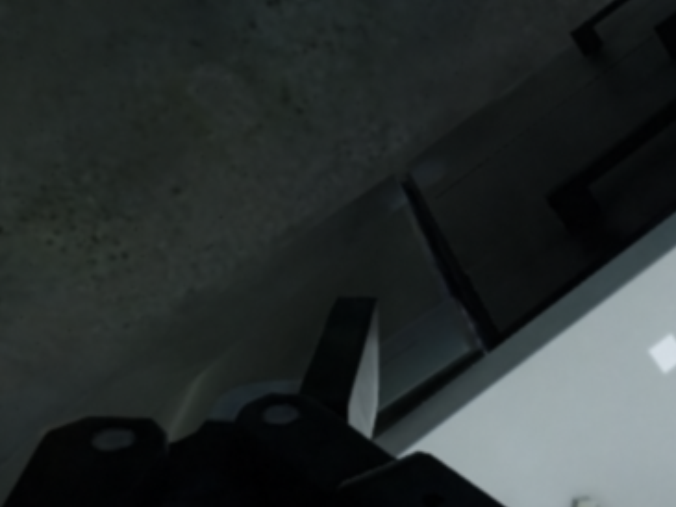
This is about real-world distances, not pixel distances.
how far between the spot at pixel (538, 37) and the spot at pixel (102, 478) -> approx. 1.24 meters
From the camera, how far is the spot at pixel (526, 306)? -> approx. 0.49 meters
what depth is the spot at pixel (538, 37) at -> approx. 1.26 meters
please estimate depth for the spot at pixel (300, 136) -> approx. 1.29 meters
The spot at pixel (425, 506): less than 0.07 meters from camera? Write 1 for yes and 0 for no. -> 0
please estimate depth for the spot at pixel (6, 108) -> approx. 1.29 meters
